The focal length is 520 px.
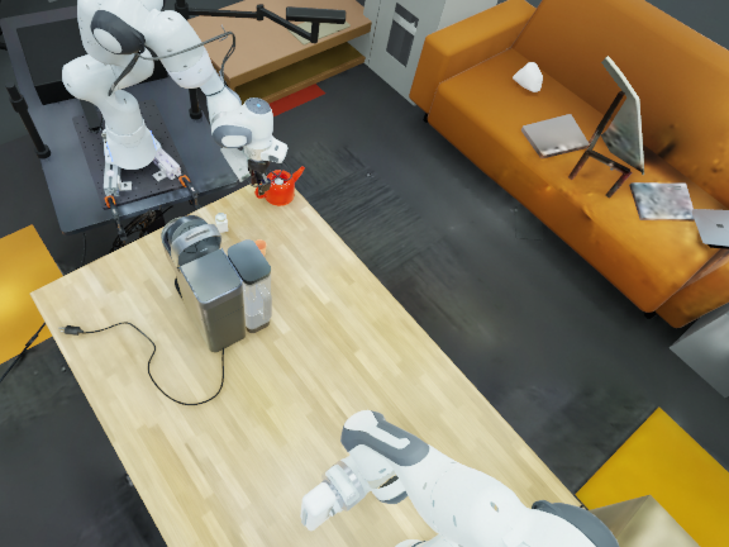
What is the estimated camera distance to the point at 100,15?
1101mm

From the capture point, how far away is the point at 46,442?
194.6cm

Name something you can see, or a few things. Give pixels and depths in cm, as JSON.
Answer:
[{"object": "grey rectangular slab", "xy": [558, 132], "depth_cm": 264.0}, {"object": "coffee machine", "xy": [199, 272], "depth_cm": 126.9}, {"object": "black power cord", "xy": [70, 331], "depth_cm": 142.7}, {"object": "clear water tank", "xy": [256, 308], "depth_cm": 141.2}, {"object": "mottled rectangular slab", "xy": [672, 201], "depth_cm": 251.0}, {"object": "slanted panel", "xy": [629, 144], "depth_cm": 236.0}]

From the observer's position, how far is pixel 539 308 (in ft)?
8.69

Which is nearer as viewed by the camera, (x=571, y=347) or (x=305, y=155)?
(x=571, y=347)

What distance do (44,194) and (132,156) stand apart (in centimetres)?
123.7

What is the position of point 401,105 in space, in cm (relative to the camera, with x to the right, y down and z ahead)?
(22.5, -103.8, 327.8)

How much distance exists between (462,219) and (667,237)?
0.92m

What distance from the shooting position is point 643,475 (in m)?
2.29

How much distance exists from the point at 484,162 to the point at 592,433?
4.525 ft

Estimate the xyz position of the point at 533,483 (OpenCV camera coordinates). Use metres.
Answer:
(0.448, 0.561, 1.449)

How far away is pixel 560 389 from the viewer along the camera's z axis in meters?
2.44

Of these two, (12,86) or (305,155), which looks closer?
(12,86)

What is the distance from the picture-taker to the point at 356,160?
2980mm

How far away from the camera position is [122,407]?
4.474 feet

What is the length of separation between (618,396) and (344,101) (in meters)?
2.17

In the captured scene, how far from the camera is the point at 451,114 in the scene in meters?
2.79

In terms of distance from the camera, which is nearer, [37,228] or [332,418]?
[332,418]
